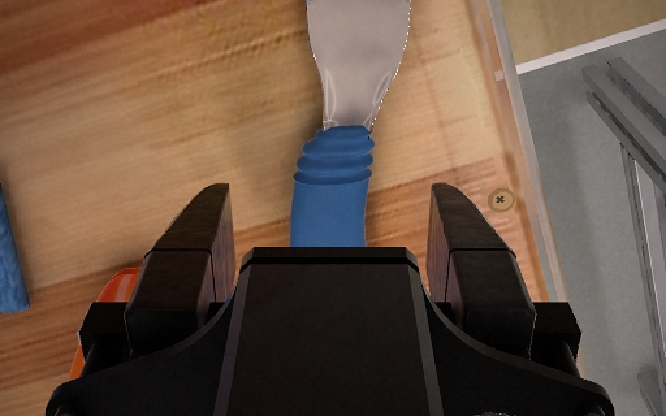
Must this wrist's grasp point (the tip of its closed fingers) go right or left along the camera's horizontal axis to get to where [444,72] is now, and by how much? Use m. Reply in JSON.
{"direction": "right", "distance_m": 0.030}

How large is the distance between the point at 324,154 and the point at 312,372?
0.103 meters

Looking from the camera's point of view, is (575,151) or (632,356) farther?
(632,356)

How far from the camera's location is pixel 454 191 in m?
0.184

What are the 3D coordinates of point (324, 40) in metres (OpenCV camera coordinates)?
(-0.002, -0.042, 0.189)

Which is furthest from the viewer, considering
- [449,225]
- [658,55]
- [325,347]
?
[658,55]

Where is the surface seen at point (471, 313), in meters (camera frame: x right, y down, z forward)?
(0.026, 0.020, 0.143)

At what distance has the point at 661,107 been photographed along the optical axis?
25.20 inches

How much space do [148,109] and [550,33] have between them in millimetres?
165

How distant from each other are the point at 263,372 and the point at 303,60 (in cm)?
11.5

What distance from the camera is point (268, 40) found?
19.4 centimetres

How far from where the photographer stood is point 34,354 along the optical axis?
0.797 feet

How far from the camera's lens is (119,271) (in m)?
0.228

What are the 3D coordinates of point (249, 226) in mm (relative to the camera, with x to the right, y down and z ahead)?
(-24, 5, 220)

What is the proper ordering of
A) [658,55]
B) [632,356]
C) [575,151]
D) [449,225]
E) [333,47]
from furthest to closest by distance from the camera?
[632,356]
[575,151]
[658,55]
[333,47]
[449,225]

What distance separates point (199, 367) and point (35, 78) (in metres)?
0.106

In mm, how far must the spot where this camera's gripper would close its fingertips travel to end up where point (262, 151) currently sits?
33

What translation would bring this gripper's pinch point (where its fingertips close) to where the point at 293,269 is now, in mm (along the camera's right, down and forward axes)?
(-6, 3, -76)

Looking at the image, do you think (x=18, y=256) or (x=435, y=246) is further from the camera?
(x=18, y=256)

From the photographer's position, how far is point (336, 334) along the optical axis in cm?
10.4

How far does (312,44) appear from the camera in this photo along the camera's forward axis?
189mm

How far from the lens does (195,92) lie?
0.659ft

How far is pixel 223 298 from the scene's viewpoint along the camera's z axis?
0.177 meters

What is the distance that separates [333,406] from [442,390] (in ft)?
0.155

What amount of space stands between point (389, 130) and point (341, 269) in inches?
3.71

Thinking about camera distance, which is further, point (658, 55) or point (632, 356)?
point (632, 356)

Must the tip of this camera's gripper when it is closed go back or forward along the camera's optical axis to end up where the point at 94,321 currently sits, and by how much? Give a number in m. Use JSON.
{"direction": "back", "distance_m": 0.039}
